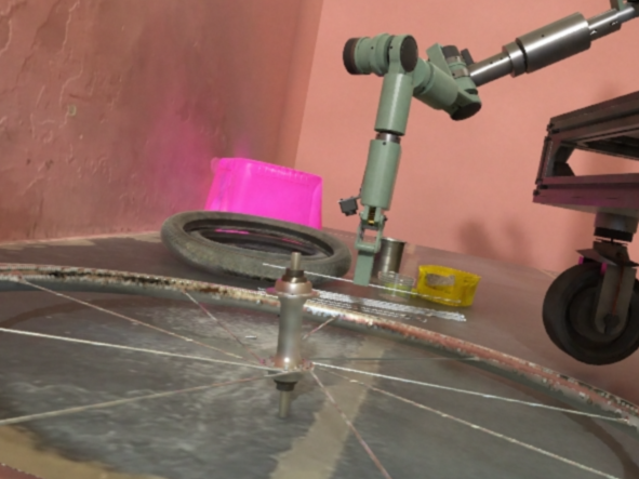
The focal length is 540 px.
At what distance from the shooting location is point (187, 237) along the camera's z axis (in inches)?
41.92

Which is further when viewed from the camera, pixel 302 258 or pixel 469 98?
pixel 302 258

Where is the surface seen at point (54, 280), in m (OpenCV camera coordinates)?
(-0.285, 0.044, 0.589)

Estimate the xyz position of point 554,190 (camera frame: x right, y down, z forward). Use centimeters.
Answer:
(34.6, -7.2, 77.4)

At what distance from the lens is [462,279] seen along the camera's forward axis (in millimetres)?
1121

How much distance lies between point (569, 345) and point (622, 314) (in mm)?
84

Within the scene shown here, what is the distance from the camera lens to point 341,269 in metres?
1.115

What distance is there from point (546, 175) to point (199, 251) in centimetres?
62.7

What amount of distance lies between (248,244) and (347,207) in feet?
2.364

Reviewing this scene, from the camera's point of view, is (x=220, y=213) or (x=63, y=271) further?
(x=220, y=213)

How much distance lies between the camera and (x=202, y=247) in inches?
40.51

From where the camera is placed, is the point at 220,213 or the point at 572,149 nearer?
the point at 572,149

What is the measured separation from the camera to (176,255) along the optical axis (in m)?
1.062

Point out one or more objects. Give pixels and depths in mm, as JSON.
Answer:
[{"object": "large black tyre", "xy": [195, 218], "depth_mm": 1258}]

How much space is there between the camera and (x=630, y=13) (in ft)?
3.175

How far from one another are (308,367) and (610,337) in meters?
0.528

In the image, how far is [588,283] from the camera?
776 mm

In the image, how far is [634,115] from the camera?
61.6cm
